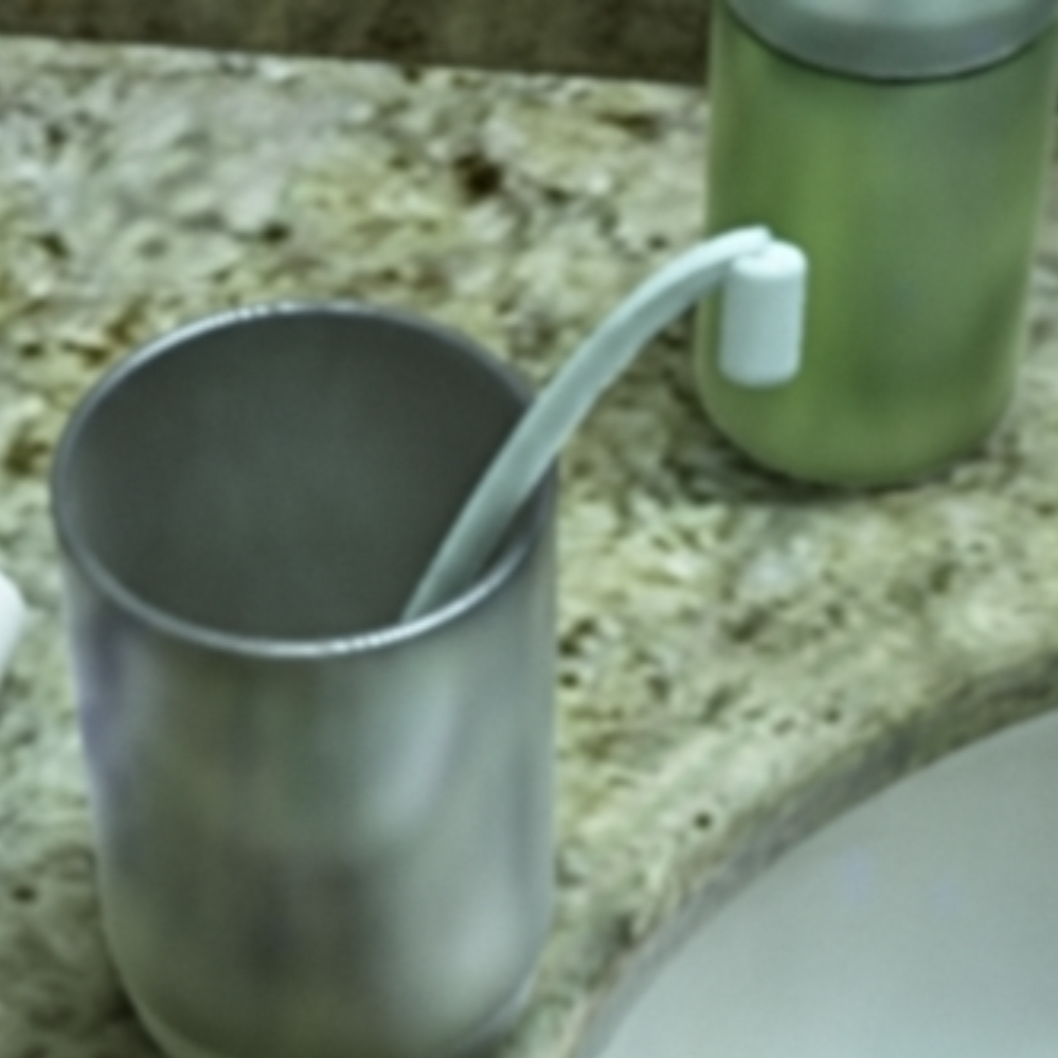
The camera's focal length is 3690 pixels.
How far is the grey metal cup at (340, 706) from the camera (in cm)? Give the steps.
True span ≈ 7.1 cm
Edges: (77, 706), (555, 706)
Apparent span = 555 - 77 = 478 px
Distance from the camera = focal length × true span / apparent span = 3690 × 7.1 / 478 = 54.8 cm
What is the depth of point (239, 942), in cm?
56.1
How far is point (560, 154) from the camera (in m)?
0.750
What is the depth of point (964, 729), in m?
0.660
